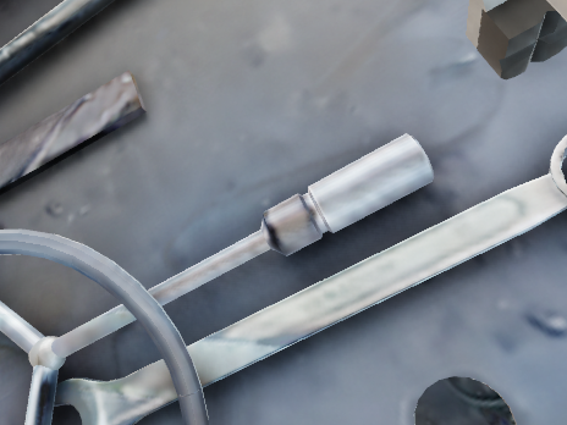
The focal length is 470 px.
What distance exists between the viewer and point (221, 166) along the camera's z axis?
0.17m

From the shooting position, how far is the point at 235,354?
0.14 m

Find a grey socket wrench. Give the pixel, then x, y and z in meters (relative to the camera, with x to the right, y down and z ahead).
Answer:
(394,165), at (0.031, -0.013, 0.137)

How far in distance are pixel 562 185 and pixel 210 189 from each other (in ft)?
0.35

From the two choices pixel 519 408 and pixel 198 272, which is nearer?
pixel 519 408

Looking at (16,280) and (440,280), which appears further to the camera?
(16,280)

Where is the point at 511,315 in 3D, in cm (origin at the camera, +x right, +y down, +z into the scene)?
(6.1, 2.8, 13.1)

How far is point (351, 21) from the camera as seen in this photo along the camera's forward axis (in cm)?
17.7

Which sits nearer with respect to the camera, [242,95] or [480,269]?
[480,269]

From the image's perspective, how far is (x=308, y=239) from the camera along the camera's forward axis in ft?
0.47

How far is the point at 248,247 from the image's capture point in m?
0.15

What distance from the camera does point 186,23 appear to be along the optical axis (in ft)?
0.66

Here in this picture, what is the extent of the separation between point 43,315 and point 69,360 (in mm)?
22

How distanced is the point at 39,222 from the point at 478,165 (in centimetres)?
16.5

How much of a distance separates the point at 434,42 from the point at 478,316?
3.62 inches

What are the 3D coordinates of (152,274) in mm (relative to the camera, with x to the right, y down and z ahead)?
(-47, 22, 166)

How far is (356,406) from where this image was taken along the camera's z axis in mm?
134

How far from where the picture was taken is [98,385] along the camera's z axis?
15.1cm
